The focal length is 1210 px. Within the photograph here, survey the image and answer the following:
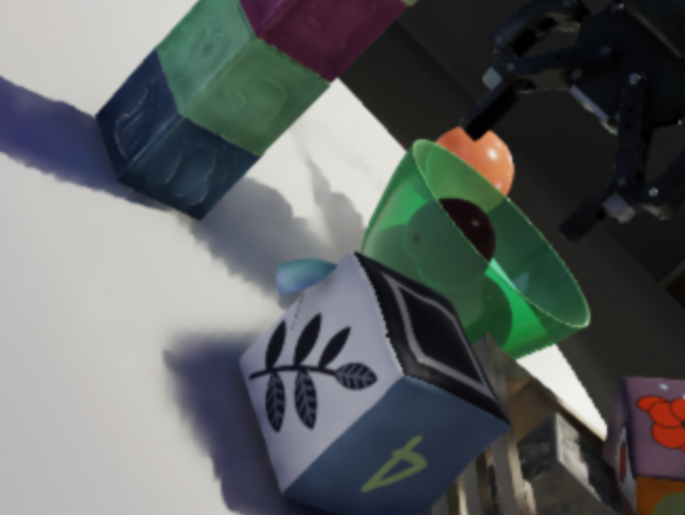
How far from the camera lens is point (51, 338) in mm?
473

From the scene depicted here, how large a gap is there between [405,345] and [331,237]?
0.896ft

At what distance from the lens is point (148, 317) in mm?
535

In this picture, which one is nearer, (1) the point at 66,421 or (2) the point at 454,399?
(1) the point at 66,421

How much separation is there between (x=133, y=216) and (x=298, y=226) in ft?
0.52

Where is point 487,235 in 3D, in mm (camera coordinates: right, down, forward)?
(83, -13, 682)

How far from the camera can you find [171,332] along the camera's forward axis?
540 millimetres

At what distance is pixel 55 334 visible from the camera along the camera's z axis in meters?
0.48

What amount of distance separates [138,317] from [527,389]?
0.819ft

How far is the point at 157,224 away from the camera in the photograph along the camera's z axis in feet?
1.98

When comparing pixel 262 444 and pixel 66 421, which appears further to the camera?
pixel 262 444

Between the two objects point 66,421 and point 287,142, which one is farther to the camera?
point 287,142

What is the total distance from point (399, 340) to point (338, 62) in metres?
0.17

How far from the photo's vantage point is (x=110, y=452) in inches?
17.66

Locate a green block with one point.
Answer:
(251, 117)

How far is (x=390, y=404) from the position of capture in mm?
485

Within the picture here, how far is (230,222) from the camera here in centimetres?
66.8

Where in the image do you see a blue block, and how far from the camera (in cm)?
(201, 176), 61.8 cm

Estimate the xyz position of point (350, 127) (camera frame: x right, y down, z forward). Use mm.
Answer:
(7, -102, 961)
